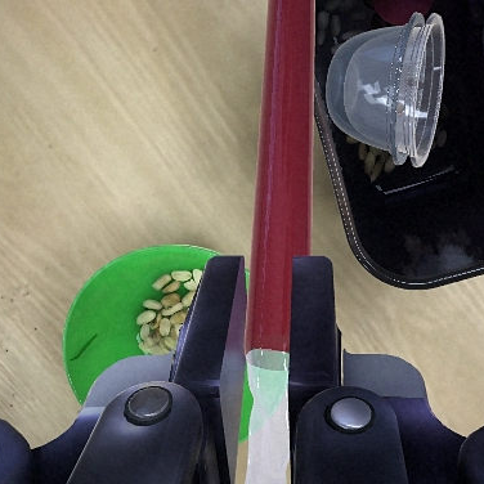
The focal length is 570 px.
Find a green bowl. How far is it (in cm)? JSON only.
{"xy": [93, 322], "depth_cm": 41.2}
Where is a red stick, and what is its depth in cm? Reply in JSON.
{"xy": [269, 334], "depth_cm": 9.9}
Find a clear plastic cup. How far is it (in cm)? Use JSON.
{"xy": [357, 88], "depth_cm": 34.6}
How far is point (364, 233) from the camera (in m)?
0.329
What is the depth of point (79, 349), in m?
0.401
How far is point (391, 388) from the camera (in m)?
0.078
